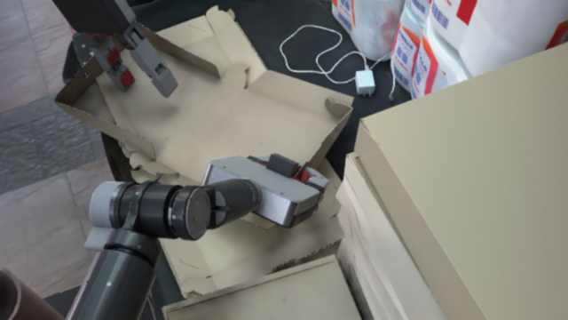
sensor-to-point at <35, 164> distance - 2286 millimeters
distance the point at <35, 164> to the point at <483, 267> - 2163 millimeters
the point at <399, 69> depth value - 1195 millimeters
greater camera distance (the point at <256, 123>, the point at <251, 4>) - the point at <251, 4>
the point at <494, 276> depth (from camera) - 453 millimeters
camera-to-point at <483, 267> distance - 457 millimeters
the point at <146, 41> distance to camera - 1060 millimeters
